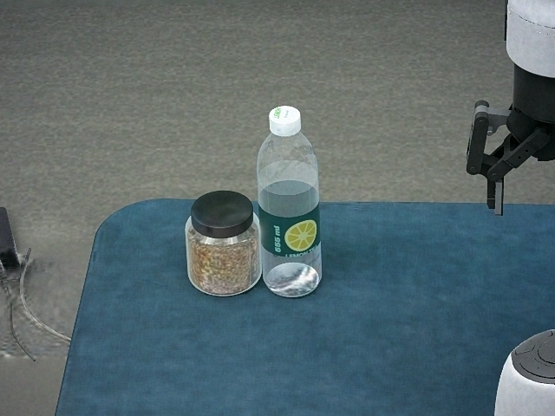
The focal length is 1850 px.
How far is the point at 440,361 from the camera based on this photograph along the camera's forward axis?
1869 millimetres

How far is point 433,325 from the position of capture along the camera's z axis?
1914mm

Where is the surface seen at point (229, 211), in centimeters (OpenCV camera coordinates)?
(-5.0, 0.3, 193.7)

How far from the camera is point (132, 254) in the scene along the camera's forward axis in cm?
202.4

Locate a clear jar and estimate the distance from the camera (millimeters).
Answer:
(228,263), 1933 millimeters

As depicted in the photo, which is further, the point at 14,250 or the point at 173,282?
the point at 14,250

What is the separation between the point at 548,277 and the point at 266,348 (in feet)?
1.040

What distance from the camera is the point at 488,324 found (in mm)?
1912

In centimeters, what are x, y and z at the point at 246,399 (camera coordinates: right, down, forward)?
(-3.1, 19.0, 183.5)

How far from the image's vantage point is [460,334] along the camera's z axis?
190.2 cm

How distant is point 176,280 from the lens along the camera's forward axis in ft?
6.515

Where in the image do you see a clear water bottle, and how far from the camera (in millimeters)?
(296, 242), 1906 millimeters

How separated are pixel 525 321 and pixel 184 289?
362mm

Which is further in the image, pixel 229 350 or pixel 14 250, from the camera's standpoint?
pixel 14 250

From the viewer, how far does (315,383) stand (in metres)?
1.849

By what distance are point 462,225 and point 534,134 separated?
549 millimetres

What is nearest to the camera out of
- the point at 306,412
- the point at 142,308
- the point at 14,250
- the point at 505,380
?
the point at 505,380

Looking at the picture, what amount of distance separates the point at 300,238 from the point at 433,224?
20.7 centimetres

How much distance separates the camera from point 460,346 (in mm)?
1887
